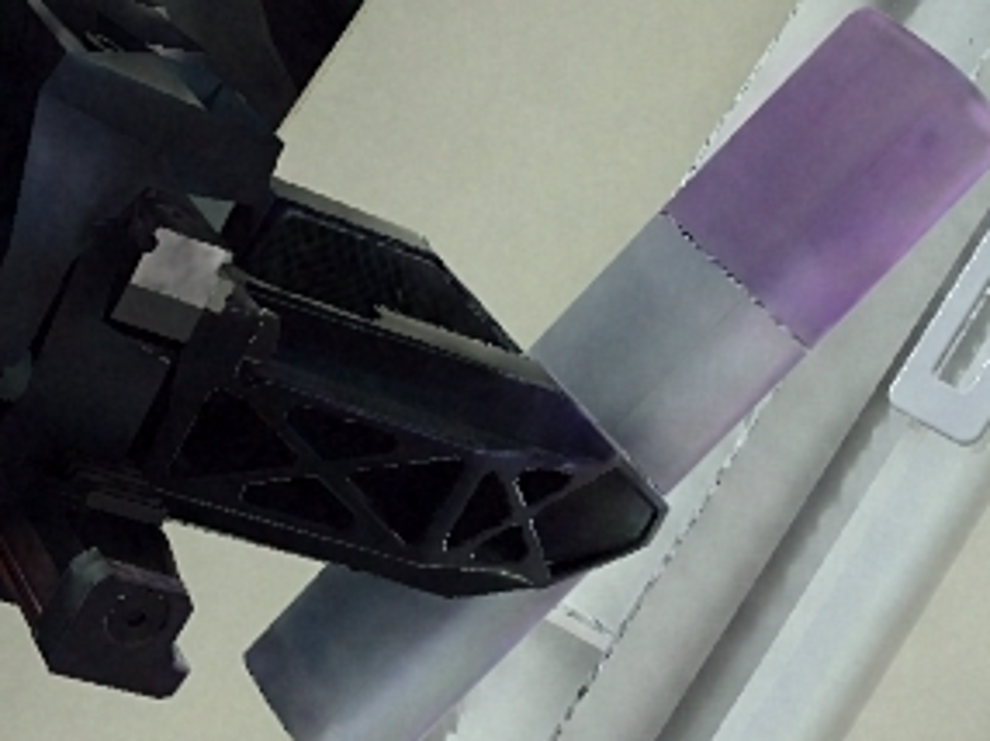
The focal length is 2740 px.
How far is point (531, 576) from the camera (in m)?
0.320
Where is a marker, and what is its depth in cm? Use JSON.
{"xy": [652, 354], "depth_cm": 33.0}
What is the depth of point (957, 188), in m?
0.331
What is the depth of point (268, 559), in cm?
45.0
